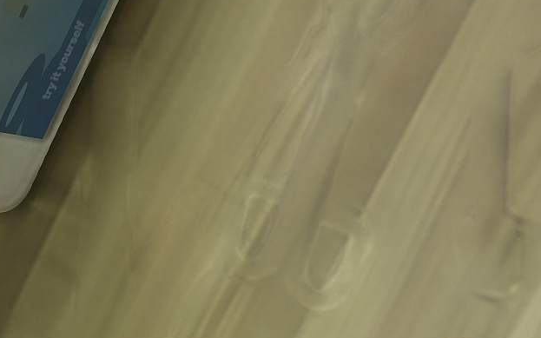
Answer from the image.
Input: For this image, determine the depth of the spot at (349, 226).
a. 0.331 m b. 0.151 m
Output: a. 0.331 m
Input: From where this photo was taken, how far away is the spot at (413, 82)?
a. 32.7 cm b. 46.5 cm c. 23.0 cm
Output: a. 32.7 cm
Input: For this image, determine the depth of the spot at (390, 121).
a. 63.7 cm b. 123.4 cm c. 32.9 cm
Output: c. 32.9 cm
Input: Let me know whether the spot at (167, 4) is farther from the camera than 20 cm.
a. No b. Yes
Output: b. Yes
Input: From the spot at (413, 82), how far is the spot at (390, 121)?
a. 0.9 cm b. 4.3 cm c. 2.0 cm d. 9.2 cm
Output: c. 2.0 cm
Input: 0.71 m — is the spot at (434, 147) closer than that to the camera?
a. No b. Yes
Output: b. Yes
